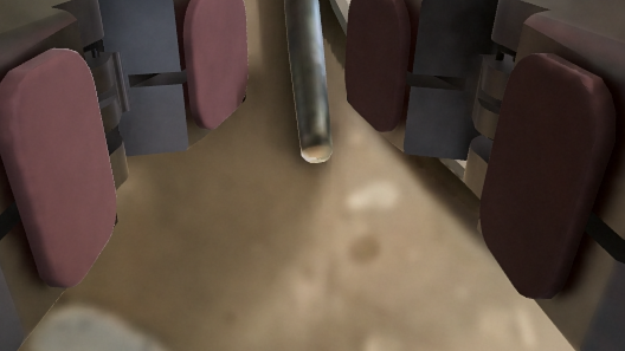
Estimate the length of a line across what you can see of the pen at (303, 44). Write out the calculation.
Actual size ≈ 1.2 cm
Edges: (287, 46), (323, 43)
Size in the image = √((323 - 287)² + (46 - 43)²) = 36 px
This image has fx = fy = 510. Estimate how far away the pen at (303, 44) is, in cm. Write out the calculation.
Distance from the camera = focal length × actual size / size in the image = 510 × 1.2 / 36 = 17.0 cm
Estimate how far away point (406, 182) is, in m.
0.163
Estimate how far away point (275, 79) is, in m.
0.173
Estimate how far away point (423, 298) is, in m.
0.152
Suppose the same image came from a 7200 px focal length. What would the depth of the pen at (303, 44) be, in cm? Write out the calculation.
Distance from the camera = focal length × actual size / size in the image = 7200 × 1.2 / 36 = 240.0 cm
